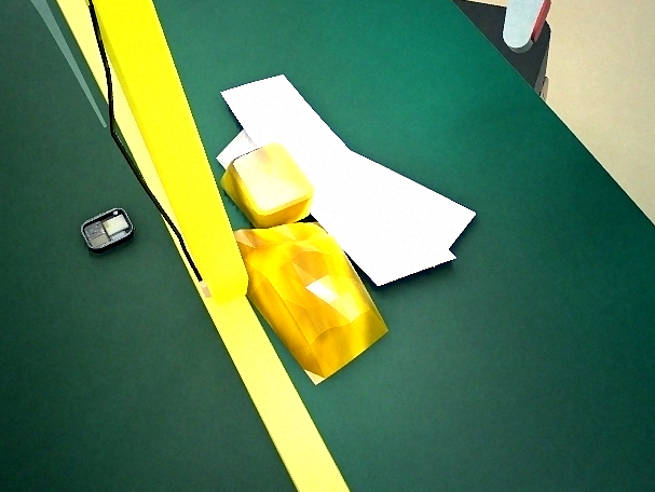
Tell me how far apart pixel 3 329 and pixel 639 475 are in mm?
539

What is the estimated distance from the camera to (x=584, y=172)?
2.883 feet

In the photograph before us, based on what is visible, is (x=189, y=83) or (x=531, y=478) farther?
(x=189, y=83)

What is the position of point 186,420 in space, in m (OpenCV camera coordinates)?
(-0.114, 0.140, 0.771)

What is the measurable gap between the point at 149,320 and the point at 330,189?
0.200 metres

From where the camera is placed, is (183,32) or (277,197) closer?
(277,197)

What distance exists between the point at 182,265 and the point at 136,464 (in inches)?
7.46

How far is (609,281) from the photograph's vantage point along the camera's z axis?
80.8 centimetres

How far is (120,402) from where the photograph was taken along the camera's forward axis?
78.6 cm

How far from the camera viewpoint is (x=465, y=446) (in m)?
0.733

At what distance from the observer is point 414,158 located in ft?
2.978

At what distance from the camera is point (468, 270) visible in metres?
0.827

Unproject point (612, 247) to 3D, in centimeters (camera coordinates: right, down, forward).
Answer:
(24.6, 0.1, 82.7)

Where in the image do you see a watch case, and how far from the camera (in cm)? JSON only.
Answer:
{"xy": [103, 236], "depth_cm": 87.7}

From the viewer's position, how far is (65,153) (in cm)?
95.7

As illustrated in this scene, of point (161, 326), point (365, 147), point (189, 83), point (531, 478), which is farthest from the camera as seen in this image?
point (189, 83)

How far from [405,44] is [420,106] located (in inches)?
3.56

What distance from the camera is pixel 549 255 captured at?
82.9cm
